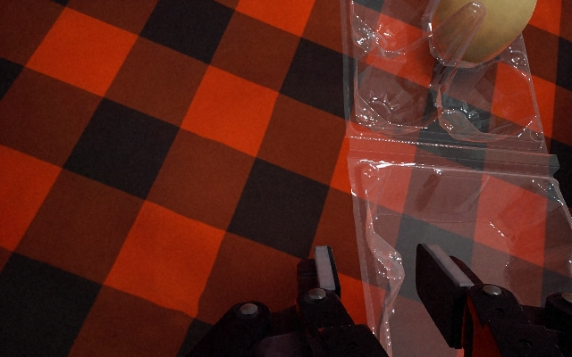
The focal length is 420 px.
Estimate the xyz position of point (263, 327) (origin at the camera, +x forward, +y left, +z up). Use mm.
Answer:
(109, 6, -39)

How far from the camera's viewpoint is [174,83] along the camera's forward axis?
0.714 ft

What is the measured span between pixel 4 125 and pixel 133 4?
0.092 metres

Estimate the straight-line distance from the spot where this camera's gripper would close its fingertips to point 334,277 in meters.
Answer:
0.038

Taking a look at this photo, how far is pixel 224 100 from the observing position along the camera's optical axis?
0.220 metres

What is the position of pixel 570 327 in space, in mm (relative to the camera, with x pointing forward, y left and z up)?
(108, -73, -38)

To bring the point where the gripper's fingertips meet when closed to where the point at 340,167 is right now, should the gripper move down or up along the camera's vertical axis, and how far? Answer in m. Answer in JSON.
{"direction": "up", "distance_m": 0.042}

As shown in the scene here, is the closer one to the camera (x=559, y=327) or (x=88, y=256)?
(x=559, y=327)

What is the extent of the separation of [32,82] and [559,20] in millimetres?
327

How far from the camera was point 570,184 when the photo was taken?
0.242 meters

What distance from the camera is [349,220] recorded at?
0.689ft

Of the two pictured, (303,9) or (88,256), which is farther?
(303,9)

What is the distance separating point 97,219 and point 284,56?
130 millimetres

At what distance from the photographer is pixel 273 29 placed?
0.241 m

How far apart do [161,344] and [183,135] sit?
98 millimetres

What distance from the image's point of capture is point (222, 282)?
18.9 centimetres

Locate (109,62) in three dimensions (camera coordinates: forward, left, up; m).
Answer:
(0.215, 0.091, 0.059)

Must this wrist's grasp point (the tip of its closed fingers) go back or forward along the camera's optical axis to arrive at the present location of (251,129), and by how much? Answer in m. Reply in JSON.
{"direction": "forward", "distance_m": 0.049}

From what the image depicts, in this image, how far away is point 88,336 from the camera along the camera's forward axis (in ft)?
0.565

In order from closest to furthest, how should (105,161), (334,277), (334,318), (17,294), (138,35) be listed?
(334,318) → (334,277) → (17,294) → (105,161) → (138,35)

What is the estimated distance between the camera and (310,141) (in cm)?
22.1

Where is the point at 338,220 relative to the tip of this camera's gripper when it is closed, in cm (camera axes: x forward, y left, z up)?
(4.1, 0.8, 1.5)

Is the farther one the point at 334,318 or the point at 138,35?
the point at 138,35

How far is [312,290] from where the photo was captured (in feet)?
0.395

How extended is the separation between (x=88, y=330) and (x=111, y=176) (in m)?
0.068

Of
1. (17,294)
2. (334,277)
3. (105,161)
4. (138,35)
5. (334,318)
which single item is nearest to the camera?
(334,318)

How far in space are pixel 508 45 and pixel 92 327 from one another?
244 millimetres
